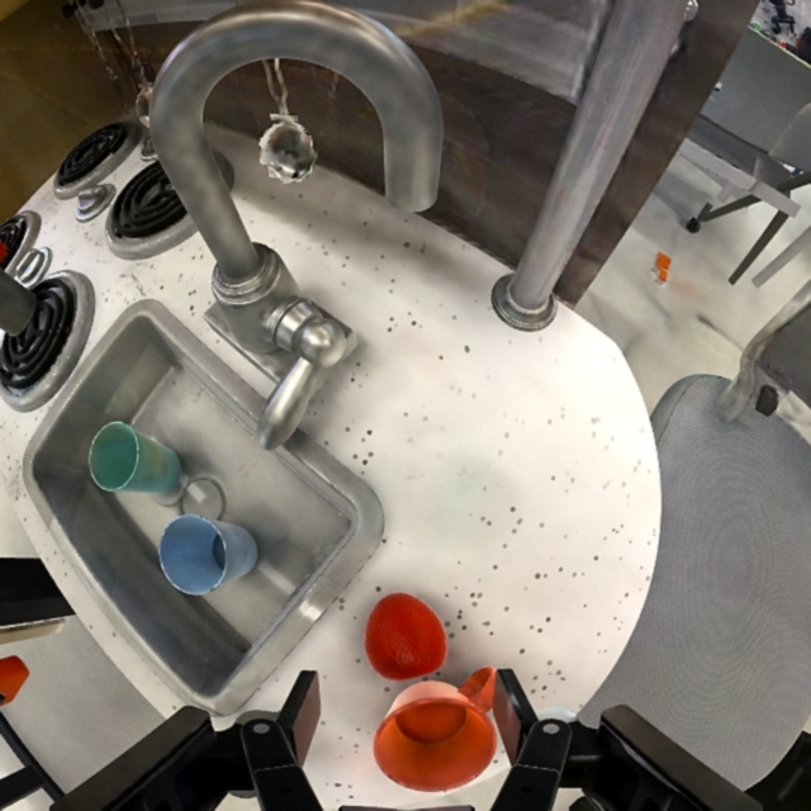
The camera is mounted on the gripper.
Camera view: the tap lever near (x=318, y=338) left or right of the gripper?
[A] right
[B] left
[B]
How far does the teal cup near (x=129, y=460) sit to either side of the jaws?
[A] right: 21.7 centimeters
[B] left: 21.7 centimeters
[B]
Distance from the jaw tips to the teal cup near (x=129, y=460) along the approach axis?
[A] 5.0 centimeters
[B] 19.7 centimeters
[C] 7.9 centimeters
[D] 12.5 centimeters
[D]
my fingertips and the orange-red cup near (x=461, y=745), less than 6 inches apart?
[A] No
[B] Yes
[B]
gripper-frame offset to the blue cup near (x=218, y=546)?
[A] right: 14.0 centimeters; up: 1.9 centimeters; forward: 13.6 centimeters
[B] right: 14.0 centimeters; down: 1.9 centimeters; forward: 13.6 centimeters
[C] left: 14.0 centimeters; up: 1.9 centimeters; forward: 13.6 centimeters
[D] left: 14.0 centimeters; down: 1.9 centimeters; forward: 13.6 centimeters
[C]
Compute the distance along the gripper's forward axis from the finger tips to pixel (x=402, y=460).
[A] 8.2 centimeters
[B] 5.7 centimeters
[A]
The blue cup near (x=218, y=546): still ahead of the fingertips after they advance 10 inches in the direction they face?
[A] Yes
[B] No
[B]
